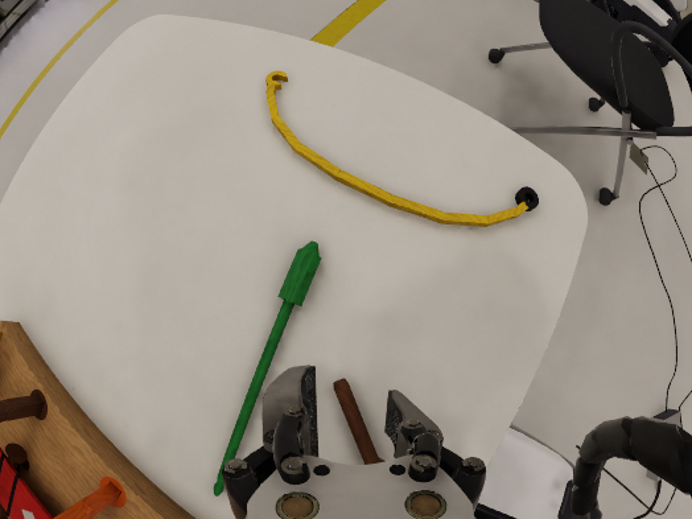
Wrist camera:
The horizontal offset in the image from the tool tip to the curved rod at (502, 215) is 12.1 cm to the right.
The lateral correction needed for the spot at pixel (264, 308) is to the left.
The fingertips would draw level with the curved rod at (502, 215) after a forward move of 7.8 cm.
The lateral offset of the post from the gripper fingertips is 0.3 cm to the left.
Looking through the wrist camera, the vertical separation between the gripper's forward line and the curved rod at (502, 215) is 10.8 cm up.
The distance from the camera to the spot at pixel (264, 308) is 23.9 cm.
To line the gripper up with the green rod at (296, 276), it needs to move 3.5 cm to the left.
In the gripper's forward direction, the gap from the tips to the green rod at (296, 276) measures 5.2 cm.
